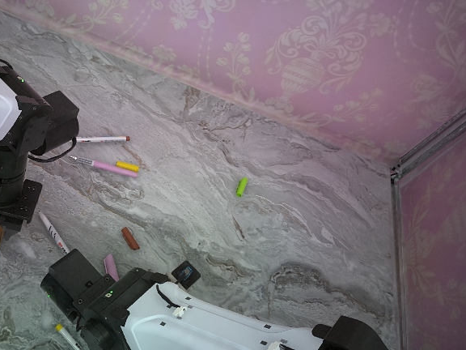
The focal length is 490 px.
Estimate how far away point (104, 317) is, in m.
0.452
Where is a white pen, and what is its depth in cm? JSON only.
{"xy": [86, 139], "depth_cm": 87.9}
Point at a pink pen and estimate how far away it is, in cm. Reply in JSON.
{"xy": [130, 173], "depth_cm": 86.7}
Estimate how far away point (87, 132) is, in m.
0.901
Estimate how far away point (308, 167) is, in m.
1.018
